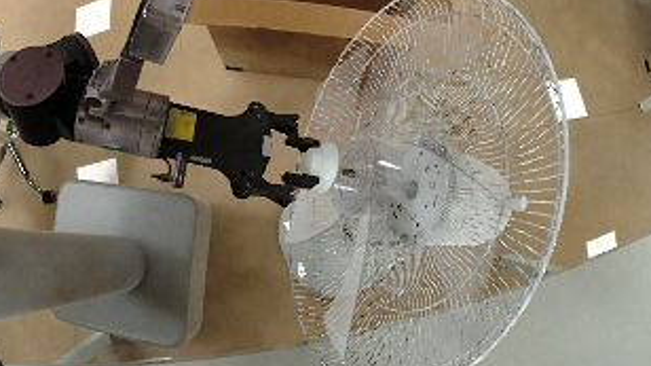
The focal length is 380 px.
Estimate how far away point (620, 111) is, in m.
1.483
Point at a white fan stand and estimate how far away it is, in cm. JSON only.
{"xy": [303, 259], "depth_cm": 125.4}
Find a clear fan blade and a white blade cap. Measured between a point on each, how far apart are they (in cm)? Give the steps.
Clear fan blade: pixel (396, 176), depth: about 34.3 cm
White blade cap: pixel (326, 172), depth: about 35.6 cm
Gap in the image plane: about 6.4 cm
Depth gap = 35.6 - 34.3 = 1.3 cm
Total distance = sqrt(gap in the image plane^2 + depth gap^2) = sqrt(6.4^2 + 1.3^2) = 6.5 cm
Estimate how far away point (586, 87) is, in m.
1.483
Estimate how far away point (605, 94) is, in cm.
148.8
